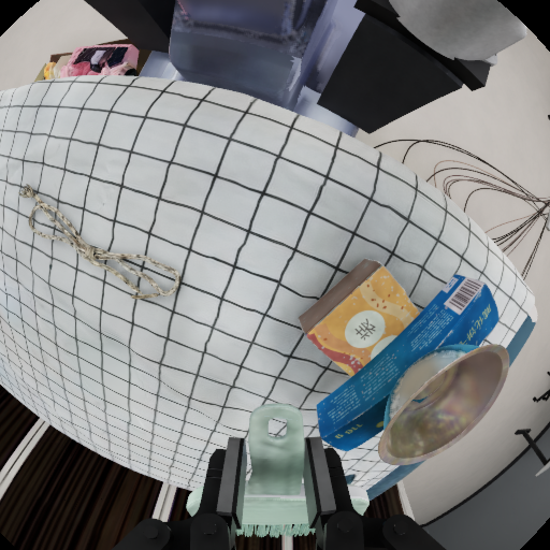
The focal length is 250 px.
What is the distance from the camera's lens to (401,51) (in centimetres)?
18.7

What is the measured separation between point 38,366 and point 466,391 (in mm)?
654

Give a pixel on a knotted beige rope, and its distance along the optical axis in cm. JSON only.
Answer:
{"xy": [91, 258], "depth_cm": 23.2}

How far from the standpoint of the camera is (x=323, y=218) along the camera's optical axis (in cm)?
23.4

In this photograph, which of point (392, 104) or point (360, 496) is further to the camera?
point (392, 104)

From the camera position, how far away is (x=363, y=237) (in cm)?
23.9

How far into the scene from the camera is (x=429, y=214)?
0.233 m

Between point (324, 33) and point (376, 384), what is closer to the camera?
point (376, 384)

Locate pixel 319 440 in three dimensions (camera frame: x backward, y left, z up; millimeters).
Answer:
(-87, -19, -68)

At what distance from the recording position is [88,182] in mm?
214

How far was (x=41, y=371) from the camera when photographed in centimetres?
30.8

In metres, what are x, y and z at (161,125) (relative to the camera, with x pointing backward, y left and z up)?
(-0.200, 0.110, 0.149)

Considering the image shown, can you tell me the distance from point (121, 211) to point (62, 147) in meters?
0.125

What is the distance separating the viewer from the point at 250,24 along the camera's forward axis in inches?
9.84

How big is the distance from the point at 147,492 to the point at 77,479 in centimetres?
23.9

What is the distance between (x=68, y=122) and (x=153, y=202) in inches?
6.55

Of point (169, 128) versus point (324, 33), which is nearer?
point (169, 128)

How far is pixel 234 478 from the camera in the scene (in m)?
0.069

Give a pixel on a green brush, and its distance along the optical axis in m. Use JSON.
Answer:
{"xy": [272, 467], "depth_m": 0.085}

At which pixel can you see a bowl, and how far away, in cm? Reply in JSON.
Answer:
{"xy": [451, 413], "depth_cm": 17.6}
